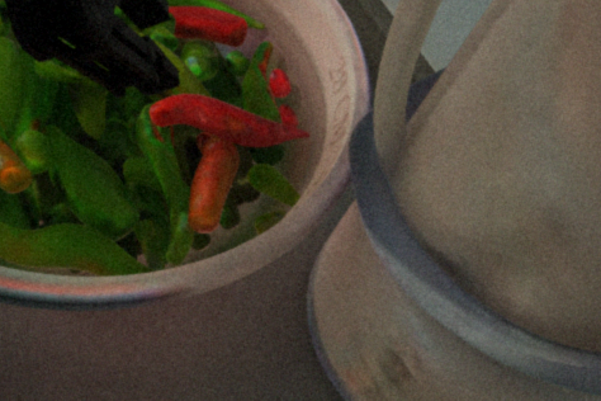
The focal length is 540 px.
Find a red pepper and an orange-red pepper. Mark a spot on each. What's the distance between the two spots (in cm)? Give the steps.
Red pepper: pixel (168, 112), depth: about 28.4 cm
Orange-red pepper: pixel (207, 182), depth: about 27.1 cm
Gap in the image plane: about 4.3 cm
Depth gap = 28.4 - 27.1 = 1.3 cm
Straight-line distance = sqrt(gap in the image plane^2 + depth gap^2) = sqrt(4.3^2 + 1.3^2) = 4.5 cm
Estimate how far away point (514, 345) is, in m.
0.164
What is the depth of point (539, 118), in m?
0.139
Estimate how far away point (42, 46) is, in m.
0.174
